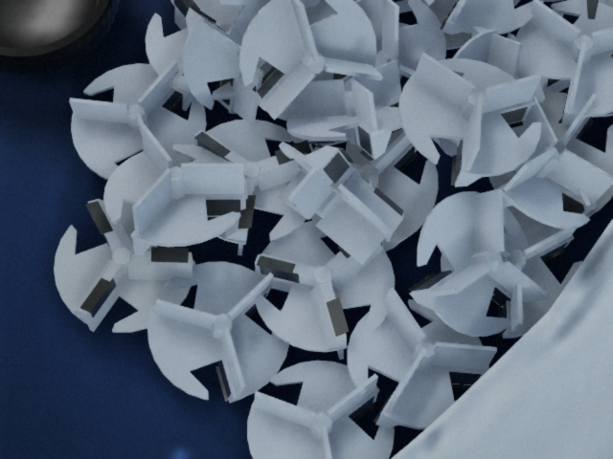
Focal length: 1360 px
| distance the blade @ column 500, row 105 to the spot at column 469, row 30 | 3.5 cm |
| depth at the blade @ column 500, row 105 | 39.8 cm |
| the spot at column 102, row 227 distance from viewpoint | 40.4 cm |
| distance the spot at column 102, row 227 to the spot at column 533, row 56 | 14.3 cm |
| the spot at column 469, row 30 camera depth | 42.0 cm |
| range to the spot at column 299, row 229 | 41.3 cm |
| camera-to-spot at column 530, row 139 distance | 39.5 cm |
